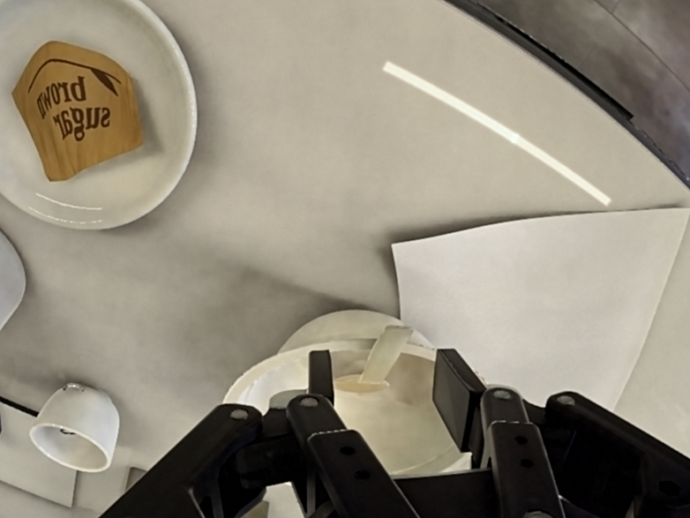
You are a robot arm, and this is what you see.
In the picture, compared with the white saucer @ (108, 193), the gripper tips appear lower.
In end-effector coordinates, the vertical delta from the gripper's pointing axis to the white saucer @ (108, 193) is 6.2 cm up.
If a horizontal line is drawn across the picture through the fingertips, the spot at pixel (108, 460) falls below it.
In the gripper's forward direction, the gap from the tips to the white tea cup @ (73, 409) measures 10.6 cm.
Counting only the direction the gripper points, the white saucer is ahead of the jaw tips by 6.0 cm.
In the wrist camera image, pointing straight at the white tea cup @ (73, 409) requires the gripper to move down.
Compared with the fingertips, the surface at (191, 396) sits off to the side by 10.9 cm left.
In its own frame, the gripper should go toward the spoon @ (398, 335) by 0.8 cm right and 0.9 cm up.
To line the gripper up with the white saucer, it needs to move 12.2 cm left.
